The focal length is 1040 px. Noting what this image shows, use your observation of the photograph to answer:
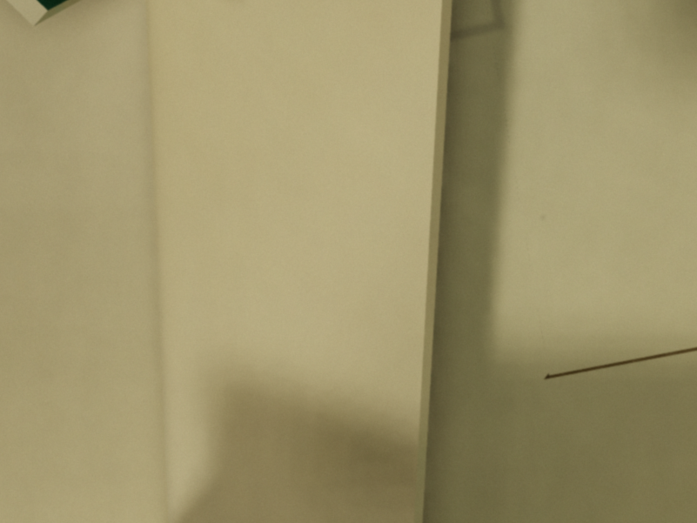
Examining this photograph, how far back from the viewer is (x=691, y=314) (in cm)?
12.4

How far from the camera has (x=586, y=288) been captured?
0.402ft

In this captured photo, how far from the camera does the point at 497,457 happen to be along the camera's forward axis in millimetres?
130

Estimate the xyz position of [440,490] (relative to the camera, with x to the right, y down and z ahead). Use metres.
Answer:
(0.012, 0.029, 0.132)

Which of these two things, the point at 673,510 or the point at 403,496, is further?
the point at 673,510

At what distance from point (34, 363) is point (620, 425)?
0.071m

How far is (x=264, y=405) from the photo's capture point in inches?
4.51

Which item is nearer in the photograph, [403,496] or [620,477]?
[403,496]

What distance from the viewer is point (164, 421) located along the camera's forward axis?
126 mm

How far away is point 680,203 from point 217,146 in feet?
0.172

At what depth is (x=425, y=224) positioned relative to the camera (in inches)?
3.74

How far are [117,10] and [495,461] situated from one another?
0.229ft

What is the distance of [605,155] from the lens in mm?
117

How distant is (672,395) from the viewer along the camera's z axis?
0.127m

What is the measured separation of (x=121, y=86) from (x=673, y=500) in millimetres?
84

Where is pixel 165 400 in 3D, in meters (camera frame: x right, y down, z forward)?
(-0.022, 0.017, 0.125)

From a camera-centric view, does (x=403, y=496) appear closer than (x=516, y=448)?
Yes

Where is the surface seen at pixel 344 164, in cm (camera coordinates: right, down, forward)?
(0.0, -0.9, 9.9)

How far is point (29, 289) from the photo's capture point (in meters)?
0.120

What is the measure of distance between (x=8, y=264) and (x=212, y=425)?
0.030 metres
